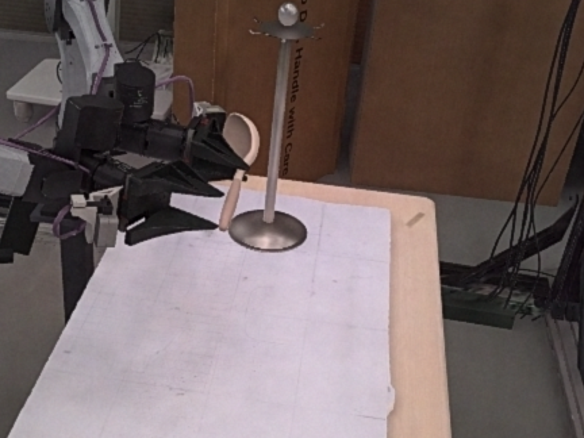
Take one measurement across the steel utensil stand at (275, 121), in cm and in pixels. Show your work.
Physical span ≈ 44.4 cm
Edges: (265, 252), (285, 2)
Apparent span = √((285 − 265)² + (252 − 2)²) = 251 px
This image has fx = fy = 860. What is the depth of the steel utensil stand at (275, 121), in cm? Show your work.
Depth = focal length × physical span ÷ apparent span = 860 × 44.4 ÷ 251 = 152.1 cm
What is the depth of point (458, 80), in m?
2.87
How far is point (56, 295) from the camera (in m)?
2.49
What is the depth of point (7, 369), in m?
2.21
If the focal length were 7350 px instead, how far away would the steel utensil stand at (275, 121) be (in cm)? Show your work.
Depth = focal length × physical span ÷ apparent span = 7350 × 44.4 ÷ 251 = 1300.2 cm
